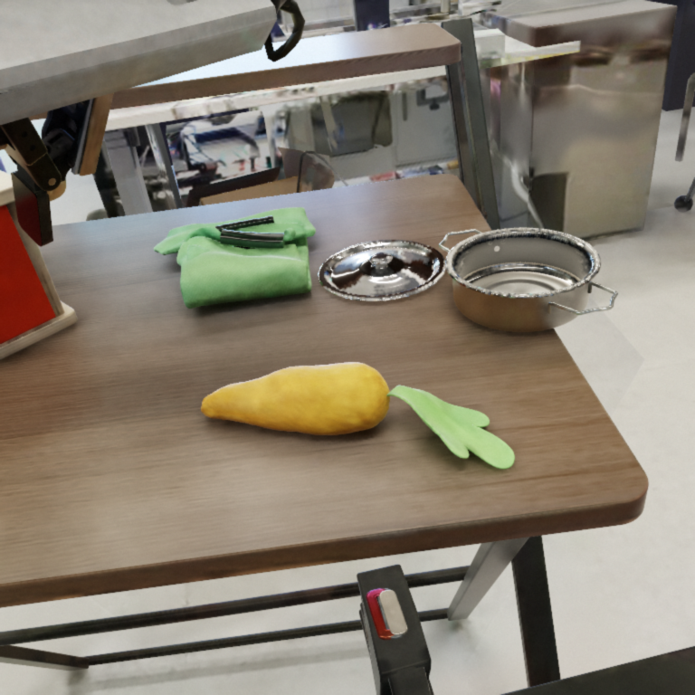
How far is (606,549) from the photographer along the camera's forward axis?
112.0cm

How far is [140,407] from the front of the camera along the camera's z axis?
40.3 cm

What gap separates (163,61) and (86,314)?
1.091 ft

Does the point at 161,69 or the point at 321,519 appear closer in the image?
the point at 161,69

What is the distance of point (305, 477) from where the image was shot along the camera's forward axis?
1.111 ft

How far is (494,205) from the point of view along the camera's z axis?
25.71 inches

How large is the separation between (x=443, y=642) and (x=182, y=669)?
40.2 cm

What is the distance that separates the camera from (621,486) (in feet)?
1.020

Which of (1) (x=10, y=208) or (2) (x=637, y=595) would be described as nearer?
(1) (x=10, y=208)

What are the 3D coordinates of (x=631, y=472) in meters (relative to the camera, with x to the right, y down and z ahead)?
(0.135, 0.060, 0.317)

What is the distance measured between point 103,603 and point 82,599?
0.041m

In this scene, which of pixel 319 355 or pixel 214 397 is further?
pixel 319 355

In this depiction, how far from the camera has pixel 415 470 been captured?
334 mm

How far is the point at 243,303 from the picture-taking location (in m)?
0.497

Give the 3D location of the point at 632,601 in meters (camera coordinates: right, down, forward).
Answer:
(0.443, 0.395, 1.038)

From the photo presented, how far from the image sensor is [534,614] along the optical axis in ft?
2.114

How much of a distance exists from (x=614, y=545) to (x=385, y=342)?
88.1 centimetres

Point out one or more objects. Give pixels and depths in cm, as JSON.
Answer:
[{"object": "green cloth", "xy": [209, 271], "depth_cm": 47.3}, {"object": "steel pot lid", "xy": [345, 279], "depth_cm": 50.7}, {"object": "carrot plushie", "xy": [300, 391], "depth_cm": 34.9}]
